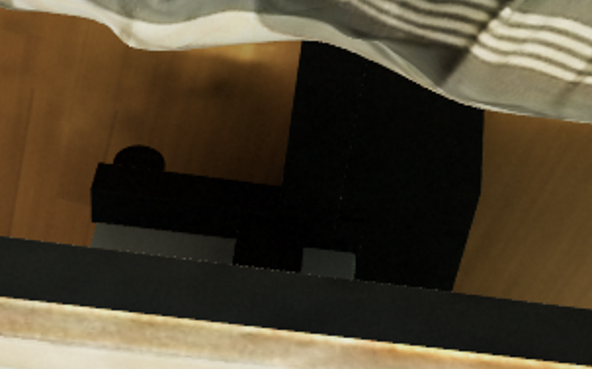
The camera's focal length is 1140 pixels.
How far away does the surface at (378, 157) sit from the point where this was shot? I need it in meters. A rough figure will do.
The camera is 1.5 meters from the surface at (378, 157).
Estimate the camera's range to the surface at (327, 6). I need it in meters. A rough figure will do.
That's 0.7 meters.
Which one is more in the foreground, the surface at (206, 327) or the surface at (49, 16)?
The surface at (206, 327) is closest.
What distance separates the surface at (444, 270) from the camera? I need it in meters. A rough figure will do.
I'd estimate 1.6 meters.
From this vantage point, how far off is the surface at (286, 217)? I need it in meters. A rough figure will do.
The depth is 1.5 meters.
